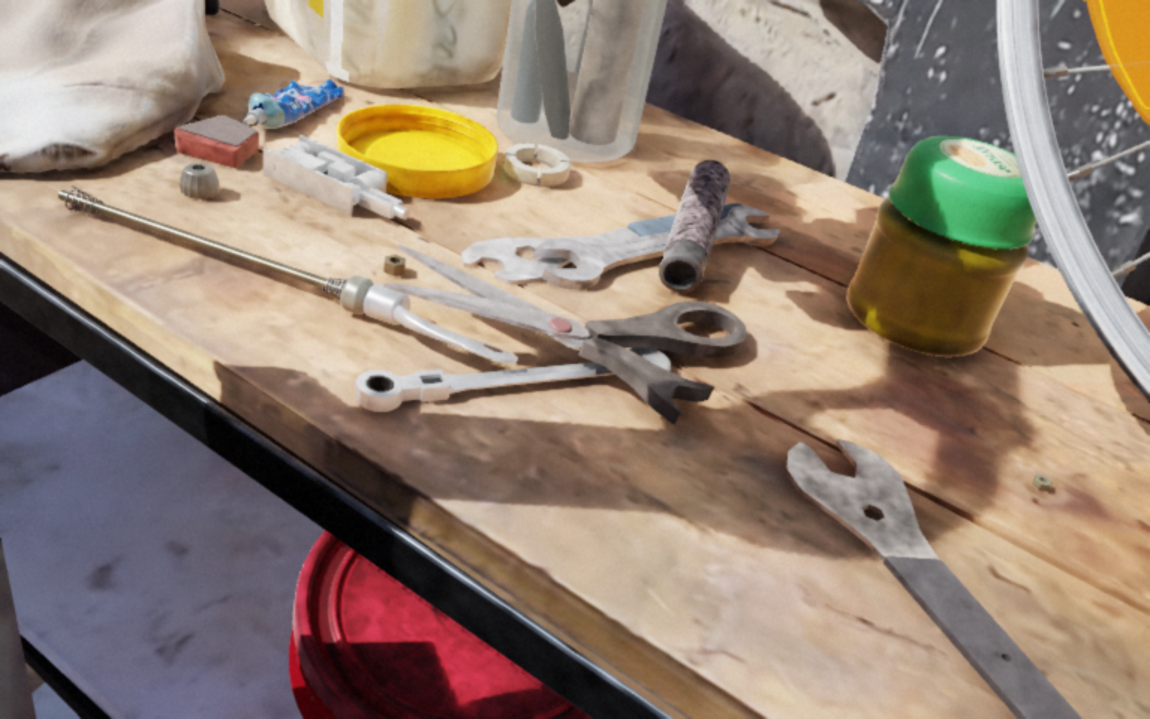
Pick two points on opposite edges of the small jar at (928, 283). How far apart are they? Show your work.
Physical size ≈ 7.1 cm
Edge pixels: (861, 259), (1000, 309)
Size in the image = √((1000 − 861)² + (309 − 259)²) = 148 px
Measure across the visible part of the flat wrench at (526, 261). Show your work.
Physical size ≈ 5.7 cm
Edge pixels: (461, 261), (570, 261)
Size in the image = 570 − 461 = 109 px
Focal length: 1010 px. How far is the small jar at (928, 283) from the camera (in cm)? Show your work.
Distance = focal length × physical size / size in the image = 1010 × 7.1 / 148 = 48.5 cm
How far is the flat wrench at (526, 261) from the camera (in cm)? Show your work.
Distance = focal length × physical size / size in the image = 1010 × 5.7 / 109 = 52.8 cm
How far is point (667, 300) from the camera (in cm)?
50.9
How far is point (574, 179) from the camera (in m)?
0.609
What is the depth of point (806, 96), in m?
0.778
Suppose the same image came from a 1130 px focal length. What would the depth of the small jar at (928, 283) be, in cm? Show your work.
Distance = focal length × physical size / size in the image = 1130 × 7.1 / 148 = 54.2 cm
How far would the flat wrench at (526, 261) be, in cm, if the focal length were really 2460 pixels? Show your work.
Distance = focal length × physical size / size in the image = 2460 × 5.7 / 109 = 128.6 cm
